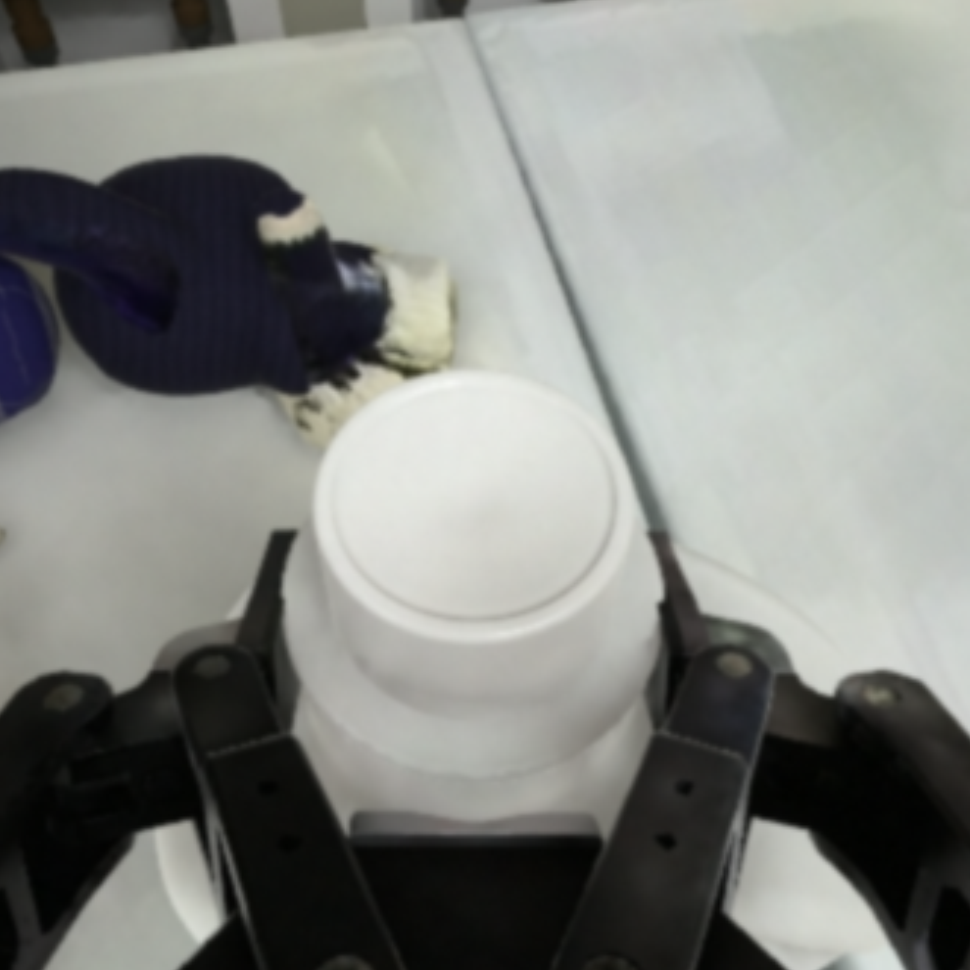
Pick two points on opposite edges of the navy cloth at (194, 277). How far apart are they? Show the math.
Real size ~ 12.4 cm
Endpoints: (158, 393), (233, 155)
Size in the image = sqrt((233 - 158)**2 + (393 - 155)**2) = 250 px
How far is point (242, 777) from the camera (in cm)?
11.4
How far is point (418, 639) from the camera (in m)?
0.13
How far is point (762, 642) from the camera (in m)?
0.15
